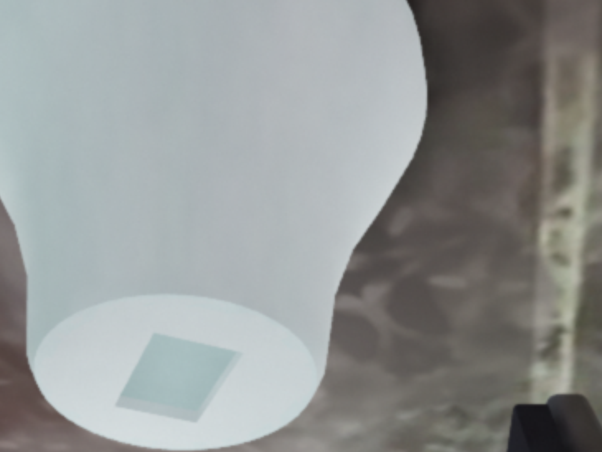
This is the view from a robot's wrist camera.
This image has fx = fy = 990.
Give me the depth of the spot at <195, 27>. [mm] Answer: 99 mm
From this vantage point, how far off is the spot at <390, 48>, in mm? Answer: 111 mm
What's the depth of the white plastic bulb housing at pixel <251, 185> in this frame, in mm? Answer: 95 mm
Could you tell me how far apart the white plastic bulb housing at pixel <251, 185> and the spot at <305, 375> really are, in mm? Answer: 20 mm
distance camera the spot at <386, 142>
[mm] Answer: 113 mm
